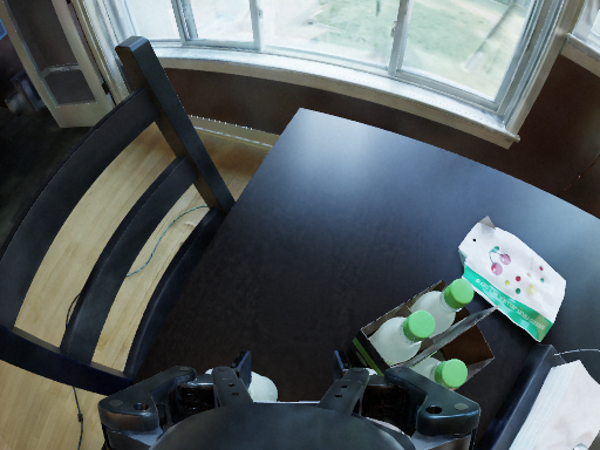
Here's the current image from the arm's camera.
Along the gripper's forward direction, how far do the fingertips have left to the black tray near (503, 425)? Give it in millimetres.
Roughly 117 millimetres.
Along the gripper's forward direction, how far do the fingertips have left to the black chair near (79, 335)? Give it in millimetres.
Roughly 118 millimetres.
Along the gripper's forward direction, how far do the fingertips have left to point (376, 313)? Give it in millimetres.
Roughly 226 millimetres.
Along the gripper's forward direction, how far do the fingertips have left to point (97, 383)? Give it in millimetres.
Roughly 139 millimetres.
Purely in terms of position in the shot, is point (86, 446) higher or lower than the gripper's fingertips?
Lower.
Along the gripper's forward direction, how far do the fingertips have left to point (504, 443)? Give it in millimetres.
Roughly 102 millimetres.
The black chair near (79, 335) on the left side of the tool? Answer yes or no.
Yes.
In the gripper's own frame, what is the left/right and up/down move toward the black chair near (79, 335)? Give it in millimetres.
273 millimetres to the left and 36 millimetres down.
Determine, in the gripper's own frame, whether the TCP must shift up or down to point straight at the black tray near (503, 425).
Down.
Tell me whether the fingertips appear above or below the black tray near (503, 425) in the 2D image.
Above.
